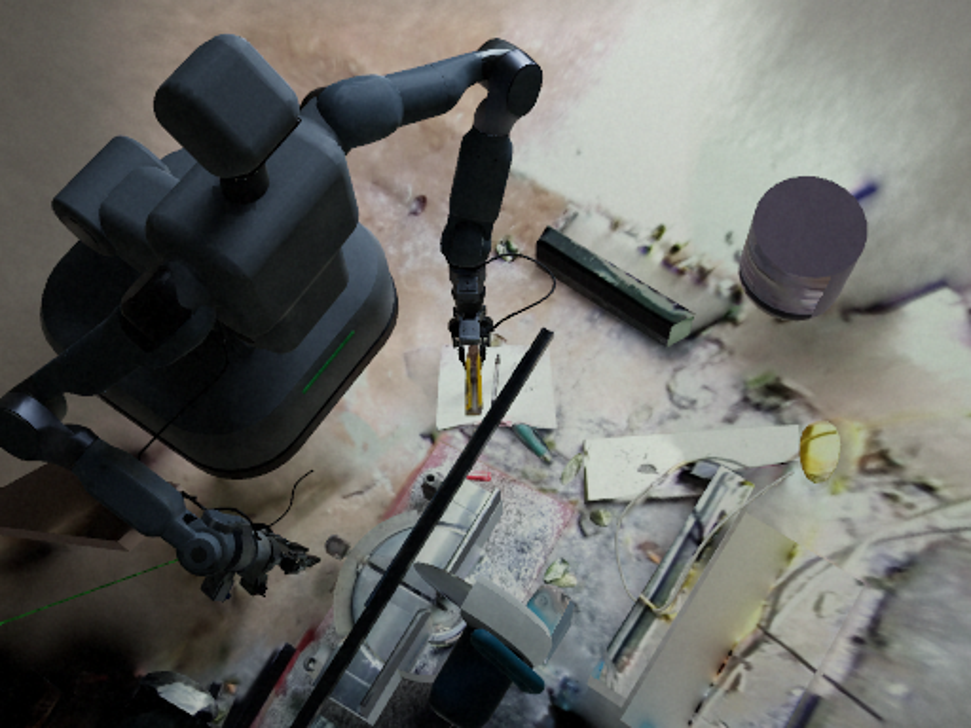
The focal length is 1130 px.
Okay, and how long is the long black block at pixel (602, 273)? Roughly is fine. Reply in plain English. Based on the photo, the length of the long black block at pixel (602, 273) is estimated at 0.4 m.
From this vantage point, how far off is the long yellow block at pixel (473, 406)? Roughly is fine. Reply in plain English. The long yellow block at pixel (473, 406) sits 2.3 m from the camera.
